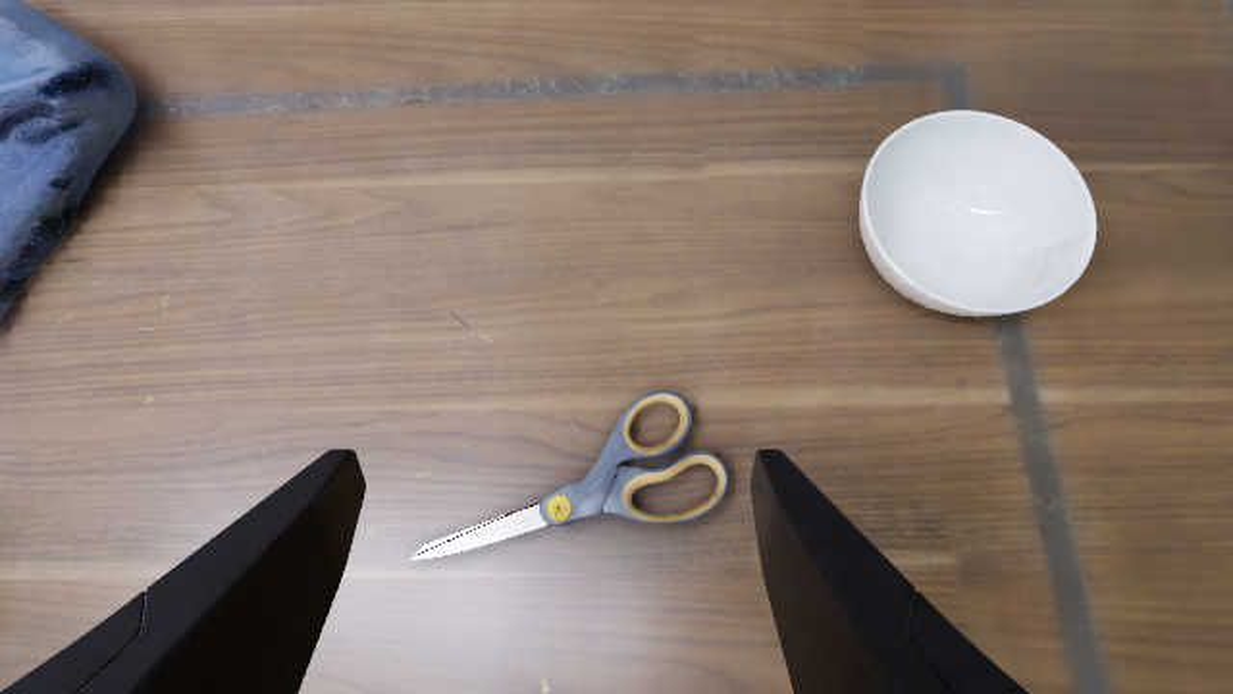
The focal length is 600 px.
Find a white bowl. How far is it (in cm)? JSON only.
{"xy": [1018, 245], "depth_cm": 40.3}
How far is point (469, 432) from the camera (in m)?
0.401
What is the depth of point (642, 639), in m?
0.361
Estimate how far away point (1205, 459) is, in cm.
38.2
